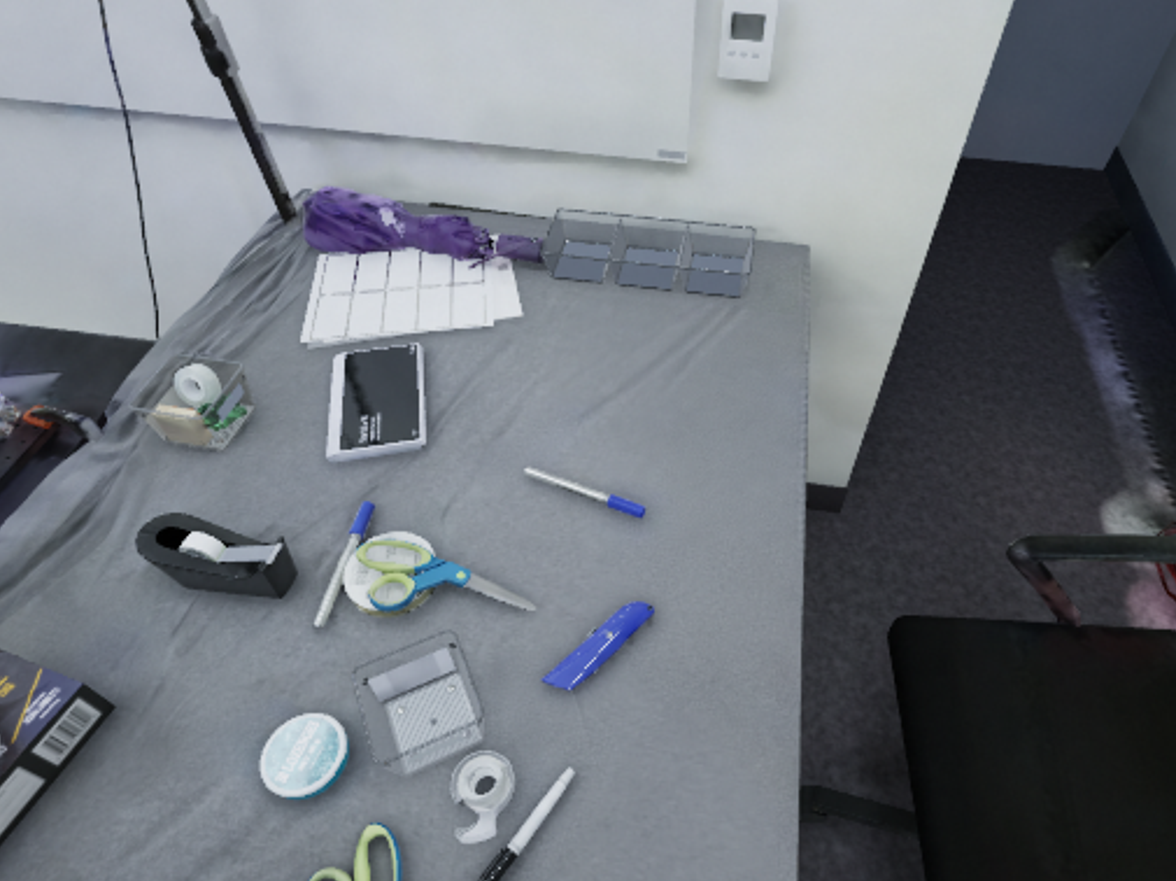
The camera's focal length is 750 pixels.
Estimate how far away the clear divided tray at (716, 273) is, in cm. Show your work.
Actual size ~ 33.5 cm
Edges: (542, 241), (751, 263)
Apparent size = sqrt((751 - 542)**2 + (263 - 241)**2) = 210 px
Depth = focal length * actual size / apparent size = 750 * 33.5 / 210 = 119.6 cm
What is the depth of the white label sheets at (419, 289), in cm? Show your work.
Actual size ~ 28.0 cm
Edges: (310, 298), (493, 283)
Apparent size = sqrt((493 - 310)**2 + (298 - 283)**2) = 184 px
Depth = focal length * actual size / apparent size = 750 * 28.0 / 184 = 114.1 cm
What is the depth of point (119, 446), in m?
0.966
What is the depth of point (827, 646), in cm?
158.9
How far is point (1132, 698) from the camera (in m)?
1.057
